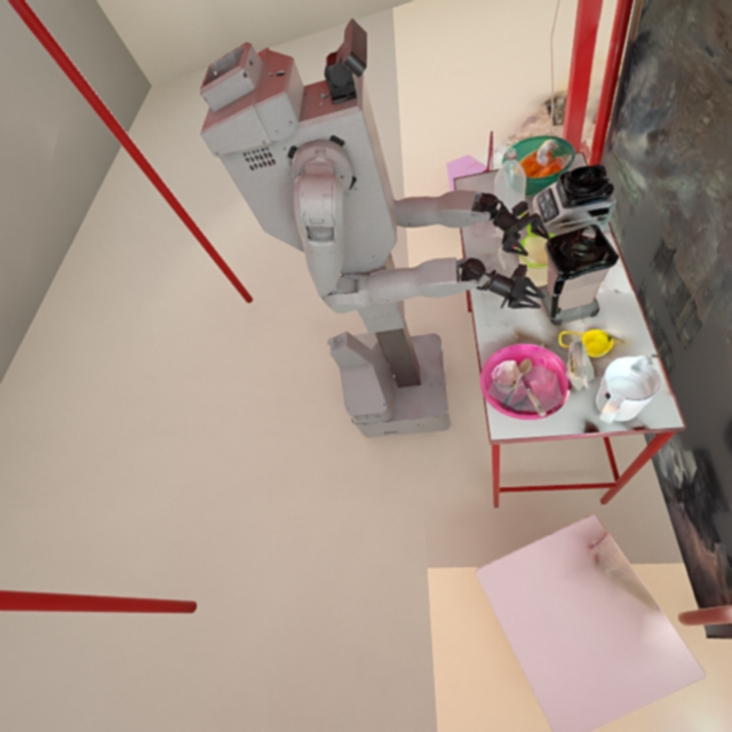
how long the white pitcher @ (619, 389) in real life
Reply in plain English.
Maybe 0.19m.

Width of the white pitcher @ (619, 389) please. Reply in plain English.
My estimate is 0.13m.

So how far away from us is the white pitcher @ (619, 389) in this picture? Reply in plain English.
Roughly 1.15m.

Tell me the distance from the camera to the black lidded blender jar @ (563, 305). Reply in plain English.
I'd say 1.31m.

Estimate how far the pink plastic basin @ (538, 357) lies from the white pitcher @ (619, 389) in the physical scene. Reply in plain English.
My estimate is 0.23m.

